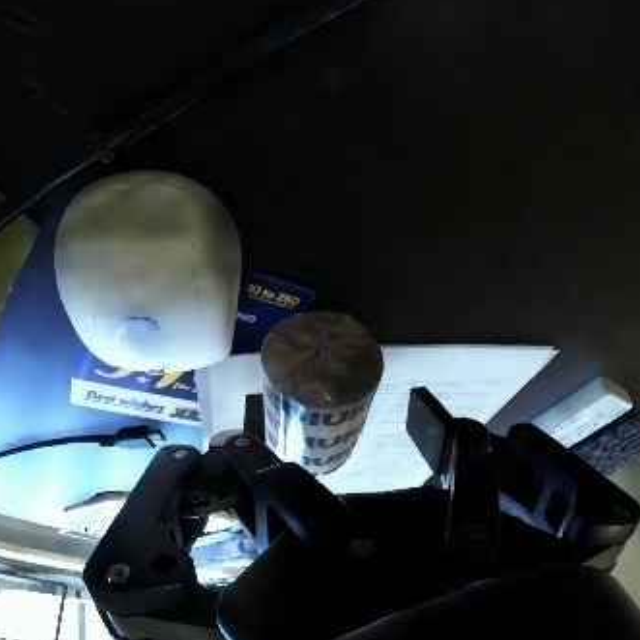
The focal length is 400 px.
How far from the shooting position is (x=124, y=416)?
0.228 meters

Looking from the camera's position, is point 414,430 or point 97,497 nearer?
point 414,430

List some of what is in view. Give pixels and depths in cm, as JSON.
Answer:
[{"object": "white flat box", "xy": [563, 420], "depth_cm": 30.2}, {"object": "black monitor cable", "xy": [155, 436], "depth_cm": 23.5}, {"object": "white computer mouse", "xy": [161, 234], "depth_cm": 10.3}]

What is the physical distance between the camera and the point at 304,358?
6.06 inches

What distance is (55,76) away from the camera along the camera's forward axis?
8.3cm

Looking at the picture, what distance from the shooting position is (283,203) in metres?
0.135

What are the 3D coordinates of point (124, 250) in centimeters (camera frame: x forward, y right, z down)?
(10.1, -5.4, -2.0)

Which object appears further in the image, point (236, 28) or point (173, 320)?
point (173, 320)

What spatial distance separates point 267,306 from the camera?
0.170 meters

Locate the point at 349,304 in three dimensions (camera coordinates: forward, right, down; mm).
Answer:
(180, 13, -7)

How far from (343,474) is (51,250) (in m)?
0.309

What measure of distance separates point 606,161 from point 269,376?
16.7 centimetres

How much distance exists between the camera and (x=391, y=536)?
80 mm

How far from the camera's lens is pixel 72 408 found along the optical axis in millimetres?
213

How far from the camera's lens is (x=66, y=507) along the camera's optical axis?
14.35 inches

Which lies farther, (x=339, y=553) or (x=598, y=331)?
(x=598, y=331)

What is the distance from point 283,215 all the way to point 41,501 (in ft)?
1.518
